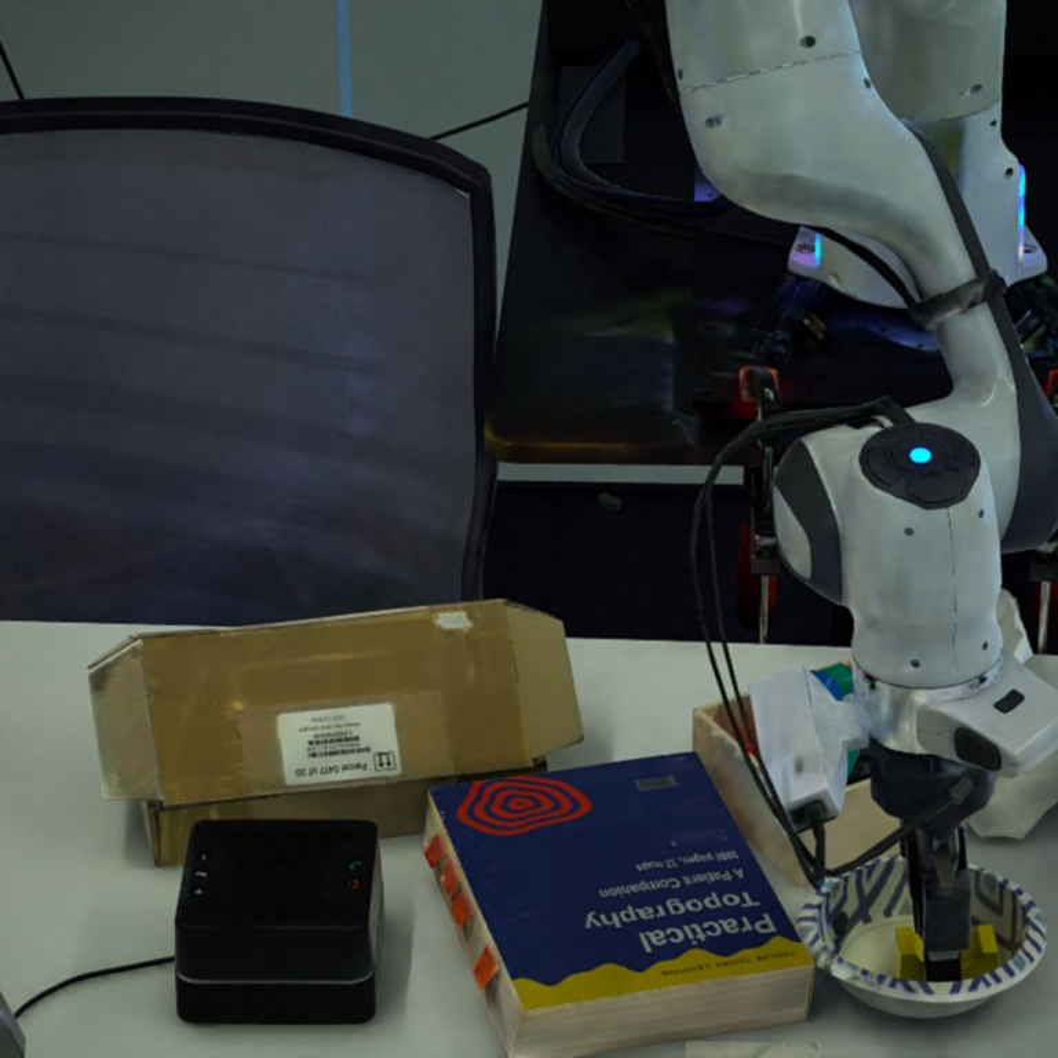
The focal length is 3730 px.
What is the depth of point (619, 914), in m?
2.287
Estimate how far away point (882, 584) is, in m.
2.113
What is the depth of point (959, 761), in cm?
214.9
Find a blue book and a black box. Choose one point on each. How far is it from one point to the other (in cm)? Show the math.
Blue book: pixel (672, 883), depth ~ 231.5 cm
Black box: pixel (254, 927), depth ~ 223.5 cm
Difference across the image ~ 25.4 cm
Depth difference = 231.5 - 223.5 = 8.0 cm
Total distance = sqrt(difference across the image**2 + depth difference**2) = sqrt(25.4**2 + 8.0**2) = 26.6 cm
